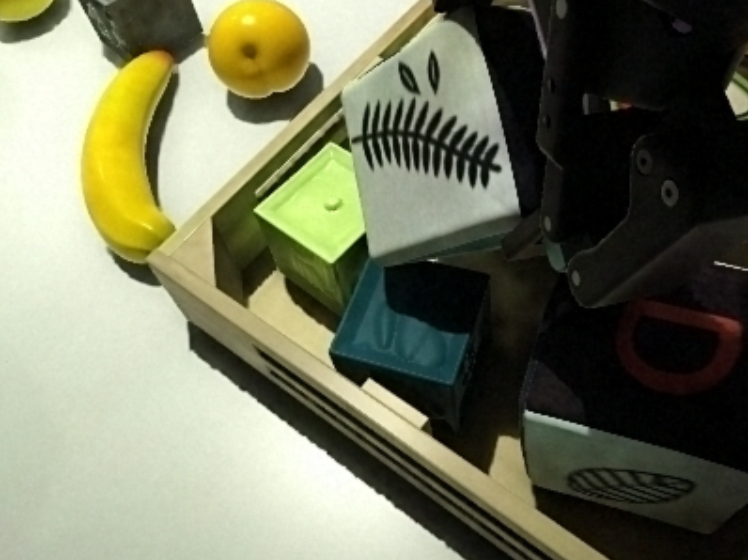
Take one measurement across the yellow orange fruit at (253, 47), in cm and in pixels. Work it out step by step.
Physical size ≈ 6.0 cm
Edge pixels: (207, 47), (309, 47)
Size in the image = 309 - 207 = 102 px
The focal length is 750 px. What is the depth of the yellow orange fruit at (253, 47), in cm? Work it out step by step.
Depth = focal length * physical size / size in the image = 750 * 6.0 / 102 = 44.1 cm
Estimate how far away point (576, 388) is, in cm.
25.2
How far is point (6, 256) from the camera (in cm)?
43.3
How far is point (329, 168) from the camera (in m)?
0.361
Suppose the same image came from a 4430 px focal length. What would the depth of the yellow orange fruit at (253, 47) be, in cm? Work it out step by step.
Depth = focal length * physical size / size in the image = 4430 * 6.0 / 102 = 260.6 cm
